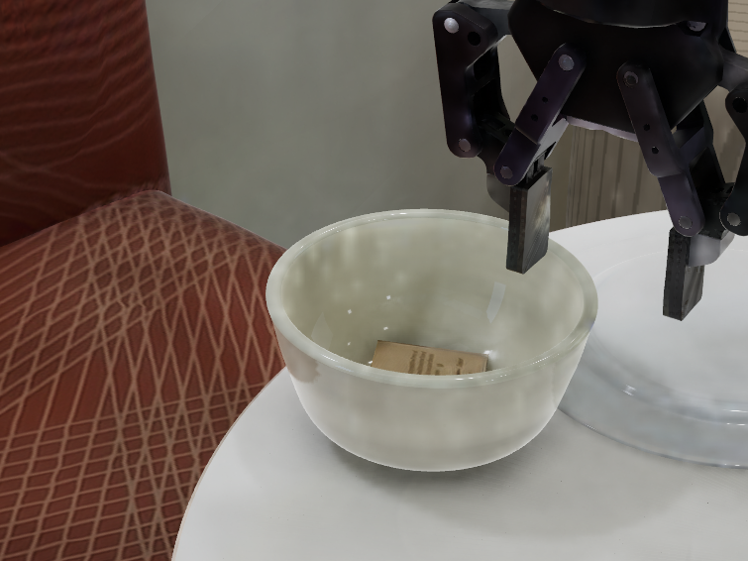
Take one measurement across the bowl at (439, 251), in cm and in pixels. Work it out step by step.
Real size ≈ 11.9 cm
Opposite edges: (277, 339), (586, 339)
Apparent size = 586 - 277 = 309 px
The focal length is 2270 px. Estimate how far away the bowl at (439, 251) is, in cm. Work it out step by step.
Depth = focal length * real size / apparent size = 2270 * 11.9 / 309 = 87.4 cm
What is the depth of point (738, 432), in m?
0.93
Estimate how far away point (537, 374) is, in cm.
86.0
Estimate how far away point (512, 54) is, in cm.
218.0
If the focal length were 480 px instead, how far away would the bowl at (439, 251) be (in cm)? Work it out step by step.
Depth = focal length * real size / apparent size = 480 * 11.9 / 309 = 18.5 cm
